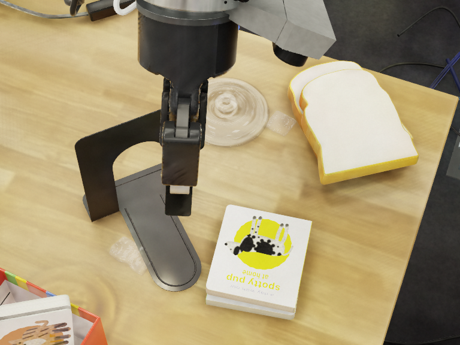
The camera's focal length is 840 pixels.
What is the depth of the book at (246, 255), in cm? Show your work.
Real size ≈ 8.9 cm
Opposite edges: (215, 249), (302, 267)
Size in the image = √((302 - 215)² + (267 - 249)²) = 89 px
Depth = focal length × real size / size in the image = 840 × 8.9 / 89 = 84.0 cm
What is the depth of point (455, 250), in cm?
168.7
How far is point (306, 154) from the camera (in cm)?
94.1
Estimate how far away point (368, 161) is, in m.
0.90
